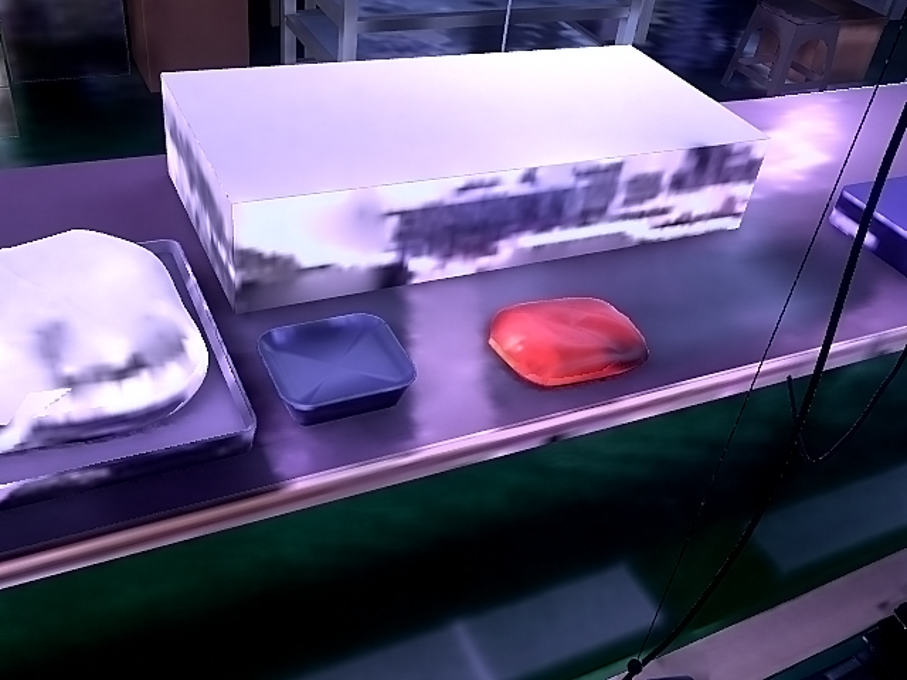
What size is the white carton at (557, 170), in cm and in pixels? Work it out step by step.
Physical size ≈ 54.2 cm
Edge pixels: (178, 194), (763, 158)
Size in the image = √((763 - 178)² + (194 - 158)²) = 586 px
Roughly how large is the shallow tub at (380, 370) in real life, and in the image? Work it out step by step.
Physical size ≈ 10.0 cm
Edge pixels: (272, 381), (405, 351)
Size in the image = √((405 - 272)² + (381 - 351)²) = 136 px
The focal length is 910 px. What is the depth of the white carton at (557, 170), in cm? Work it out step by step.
Distance from the camera = focal length · physical size / size in the image = 910 · 54.2 / 586 = 84.2 cm
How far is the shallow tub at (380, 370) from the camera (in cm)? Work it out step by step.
Distance from the camera = focal length · physical size / size in the image = 910 · 10.0 / 136 = 66.9 cm
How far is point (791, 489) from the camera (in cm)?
136.2
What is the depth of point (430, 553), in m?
1.20
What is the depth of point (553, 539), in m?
1.24
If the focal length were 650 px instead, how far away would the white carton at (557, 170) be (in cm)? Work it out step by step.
Distance from the camera = focal length · physical size / size in the image = 650 · 54.2 / 586 = 60.1 cm
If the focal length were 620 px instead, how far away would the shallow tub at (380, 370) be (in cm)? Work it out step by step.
Distance from the camera = focal length · physical size / size in the image = 620 · 10.0 / 136 = 45.6 cm
